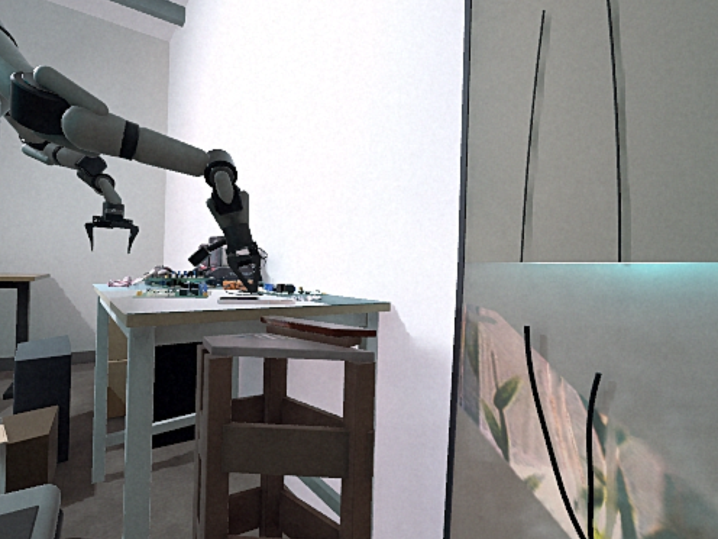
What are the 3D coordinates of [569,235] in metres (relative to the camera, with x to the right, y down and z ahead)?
(0.308, -0.051, 0.569)

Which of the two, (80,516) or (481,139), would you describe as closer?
(481,139)

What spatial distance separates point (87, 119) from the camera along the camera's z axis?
505mm

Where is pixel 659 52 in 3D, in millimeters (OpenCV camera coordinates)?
(378, -278, 500)

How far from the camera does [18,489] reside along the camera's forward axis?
1.020m

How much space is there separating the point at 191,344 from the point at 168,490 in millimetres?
585

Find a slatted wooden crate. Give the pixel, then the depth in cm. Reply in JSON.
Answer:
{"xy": [233, 441], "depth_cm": 50.3}

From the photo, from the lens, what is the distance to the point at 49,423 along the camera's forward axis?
1146 millimetres

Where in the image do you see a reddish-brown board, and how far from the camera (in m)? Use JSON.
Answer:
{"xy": [291, 322], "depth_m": 0.604}

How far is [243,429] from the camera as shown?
0.504 meters

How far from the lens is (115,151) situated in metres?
0.547

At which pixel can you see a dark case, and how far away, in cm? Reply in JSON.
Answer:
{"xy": [44, 371], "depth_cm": 126.7}

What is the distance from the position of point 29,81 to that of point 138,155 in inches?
6.64

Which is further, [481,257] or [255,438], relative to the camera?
[481,257]

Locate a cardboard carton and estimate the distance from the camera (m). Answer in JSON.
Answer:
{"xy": [18, 441], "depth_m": 1.018}

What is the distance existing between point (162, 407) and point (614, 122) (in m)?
1.775

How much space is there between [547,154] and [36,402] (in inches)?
72.29

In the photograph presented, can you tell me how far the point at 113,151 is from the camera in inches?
21.50

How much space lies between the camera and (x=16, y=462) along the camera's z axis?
3.332ft

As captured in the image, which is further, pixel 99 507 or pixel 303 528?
pixel 99 507

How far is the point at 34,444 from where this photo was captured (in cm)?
104.9
